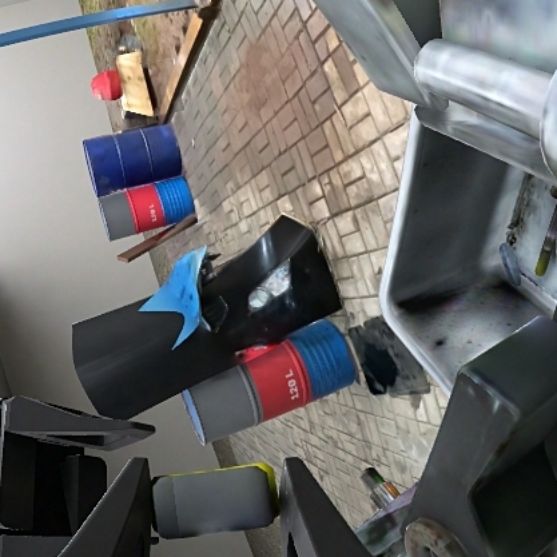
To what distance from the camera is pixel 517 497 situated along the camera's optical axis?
3.96 inches

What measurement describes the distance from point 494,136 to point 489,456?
59mm

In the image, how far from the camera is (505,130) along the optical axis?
85mm

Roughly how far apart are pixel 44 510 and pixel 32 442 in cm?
4.7

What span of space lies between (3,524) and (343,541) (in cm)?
21.8

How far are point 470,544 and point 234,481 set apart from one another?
6.1 cm

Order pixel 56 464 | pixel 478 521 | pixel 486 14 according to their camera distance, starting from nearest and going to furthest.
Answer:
pixel 486 14, pixel 478 521, pixel 56 464

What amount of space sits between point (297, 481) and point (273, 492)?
0.012m

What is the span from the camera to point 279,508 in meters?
0.097

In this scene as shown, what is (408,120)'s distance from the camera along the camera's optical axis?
1722 mm

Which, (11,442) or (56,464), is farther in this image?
(56,464)

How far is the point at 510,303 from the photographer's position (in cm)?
40.4

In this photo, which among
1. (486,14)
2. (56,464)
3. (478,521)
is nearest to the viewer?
(486,14)

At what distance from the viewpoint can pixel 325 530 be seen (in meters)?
0.073

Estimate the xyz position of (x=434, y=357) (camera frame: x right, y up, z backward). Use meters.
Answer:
(0.119, -0.062, -0.377)

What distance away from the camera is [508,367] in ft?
0.283

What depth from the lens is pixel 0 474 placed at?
0.222 metres

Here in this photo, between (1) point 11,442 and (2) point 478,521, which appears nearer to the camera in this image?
(2) point 478,521

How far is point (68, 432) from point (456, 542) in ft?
0.603

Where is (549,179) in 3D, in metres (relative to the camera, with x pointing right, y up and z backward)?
(0.049, 0.016, -0.082)

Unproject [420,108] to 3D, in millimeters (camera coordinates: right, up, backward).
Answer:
(32, 36, -105)

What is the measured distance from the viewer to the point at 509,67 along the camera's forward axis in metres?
0.071
